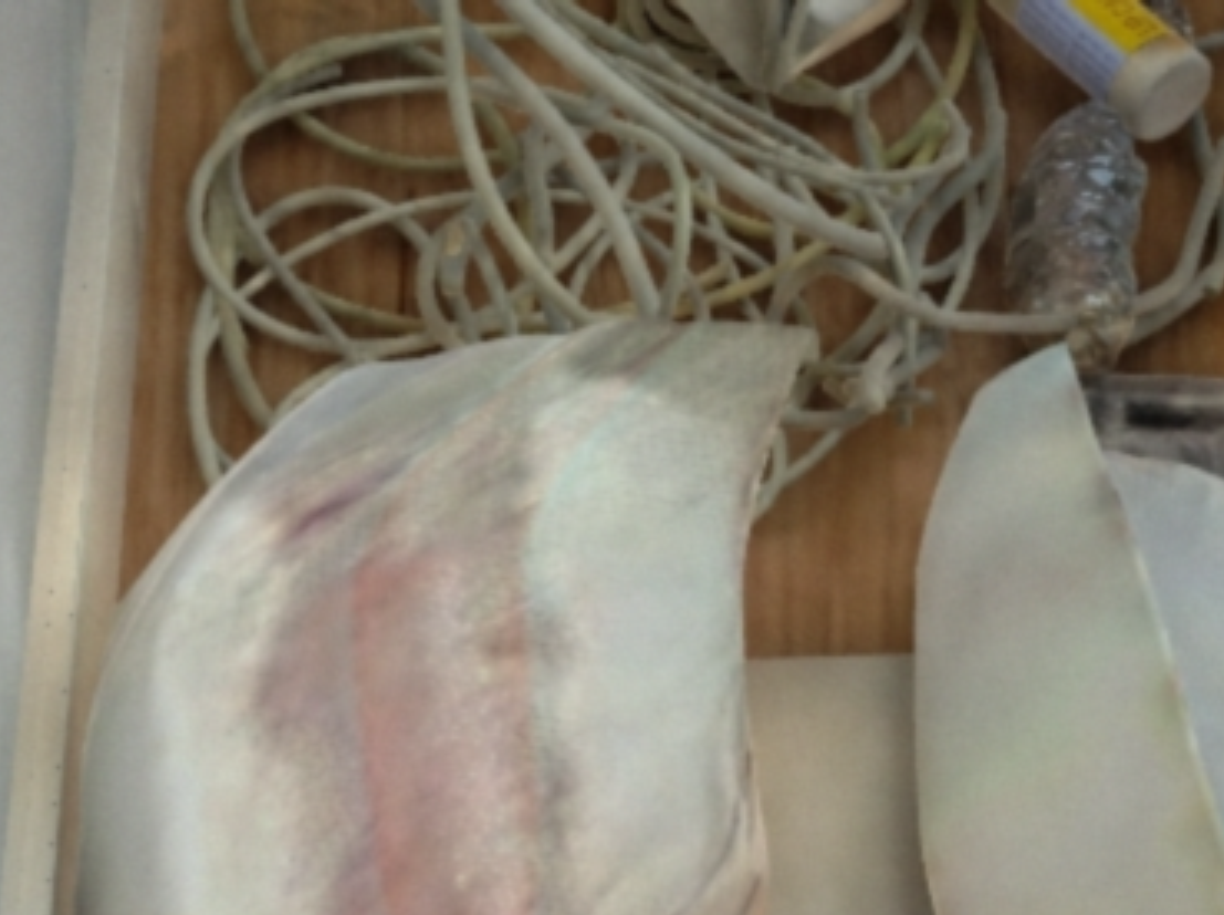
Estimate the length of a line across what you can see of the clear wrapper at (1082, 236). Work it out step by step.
Real size ≈ 2.8 cm
Edges: (1008, 228), (1134, 242)
Size in the image = sqrt((1134 - 1008)^2 + (242 - 228)^2) = 127 px
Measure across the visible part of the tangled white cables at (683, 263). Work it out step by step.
Real size ≈ 17.1 cm
Edges: (196, 263), (974, 263)
Size in the image = 974 - 196 = 778 px
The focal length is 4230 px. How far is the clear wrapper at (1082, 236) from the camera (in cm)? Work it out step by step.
Distance from the camera = focal length * real size / size in the image = 4230 * 2.8 / 127 = 93.3 cm
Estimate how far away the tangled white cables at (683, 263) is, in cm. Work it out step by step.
Distance from the camera = focal length * real size / size in the image = 4230 * 17.1 / 778 = 93.0 cm
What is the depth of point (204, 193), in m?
0.943
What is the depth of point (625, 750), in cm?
74.7
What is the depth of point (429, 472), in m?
0.775
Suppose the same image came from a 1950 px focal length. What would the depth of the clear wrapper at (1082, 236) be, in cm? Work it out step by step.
Distance from the camera = focal length * real size / size in the image = 1950 * 2.8 / 127 = 43.0 cm
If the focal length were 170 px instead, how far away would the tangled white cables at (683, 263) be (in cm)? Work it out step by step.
Distance from the camera = focal length * real size / size in the image = 170 * 17.1 / 778 = 3.7 cm
